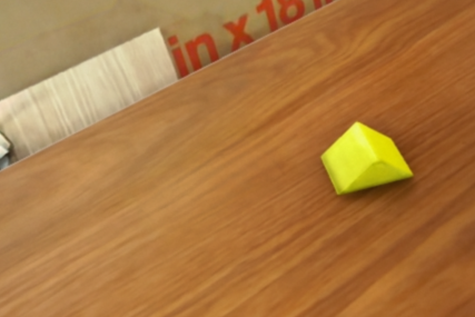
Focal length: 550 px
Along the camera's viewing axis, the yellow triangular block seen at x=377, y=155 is 26.9 centimeters out.
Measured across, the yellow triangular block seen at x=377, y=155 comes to 4.0 centimeters.
